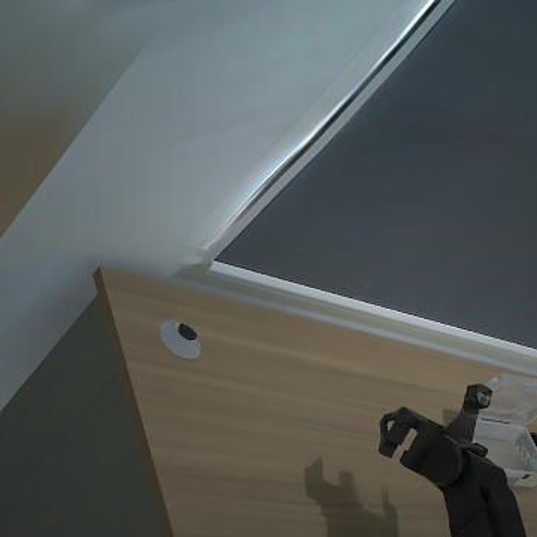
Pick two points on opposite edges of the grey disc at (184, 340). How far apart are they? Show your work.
Actual span ≈ 6.0 cm
Edges: (161, 329), (199, 348)
Span in pixels = √((199 - 161)² + (348 - 329)²) = 42 px
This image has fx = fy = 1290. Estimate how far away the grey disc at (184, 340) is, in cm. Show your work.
Depth = focal length · actual span / span in pixels = 1290 · 6.0 / 42 = 184.3 cm
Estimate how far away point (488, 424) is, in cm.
208.3
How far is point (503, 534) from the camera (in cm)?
145.8
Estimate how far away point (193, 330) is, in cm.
179.2
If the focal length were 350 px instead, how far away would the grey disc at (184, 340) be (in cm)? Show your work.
Depth = focal length · actual span / span in pixels = 350 · 6.0 / 42 = 50.0 cm
